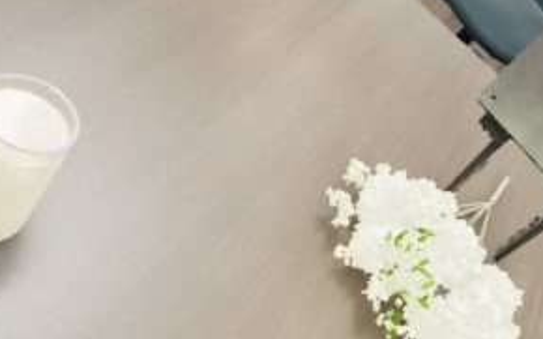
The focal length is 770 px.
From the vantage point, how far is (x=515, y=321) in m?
0.654

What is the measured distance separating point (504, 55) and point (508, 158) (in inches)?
49.35

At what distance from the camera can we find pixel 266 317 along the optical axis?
51.1 cm

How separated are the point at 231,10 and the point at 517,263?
1.168ft

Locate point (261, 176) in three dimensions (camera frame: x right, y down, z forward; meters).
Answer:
(-0.007, 0.006, 0.593)

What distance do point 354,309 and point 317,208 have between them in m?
0.088

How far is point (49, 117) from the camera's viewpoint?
418 millimetres

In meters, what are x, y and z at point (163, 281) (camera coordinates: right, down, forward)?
(-0.066, 0.069, 0.485)

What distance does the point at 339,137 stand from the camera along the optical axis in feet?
2.232

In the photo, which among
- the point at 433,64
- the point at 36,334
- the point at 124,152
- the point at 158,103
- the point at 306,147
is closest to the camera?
the point at 36,334

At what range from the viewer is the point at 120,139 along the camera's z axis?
0.540 m

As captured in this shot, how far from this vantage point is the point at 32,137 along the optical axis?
1.325 ft

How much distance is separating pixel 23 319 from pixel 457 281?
0.300 metres

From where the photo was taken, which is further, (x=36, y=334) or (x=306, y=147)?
(x=306, y=147)

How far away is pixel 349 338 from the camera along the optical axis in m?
0.539

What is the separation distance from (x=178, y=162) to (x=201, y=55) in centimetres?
12.7

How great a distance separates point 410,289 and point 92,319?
0.210 m

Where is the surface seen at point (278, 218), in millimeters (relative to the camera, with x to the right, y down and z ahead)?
(5, 36, 575)

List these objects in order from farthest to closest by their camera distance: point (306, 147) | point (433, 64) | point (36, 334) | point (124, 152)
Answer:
point (433, 64) → point (306, 147) → point (124, 152) → point (36, 334)

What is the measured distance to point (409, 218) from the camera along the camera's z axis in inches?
22.50

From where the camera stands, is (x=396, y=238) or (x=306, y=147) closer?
(x=396, y=238)

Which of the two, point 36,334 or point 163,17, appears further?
point 163,17

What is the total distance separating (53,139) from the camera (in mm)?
410
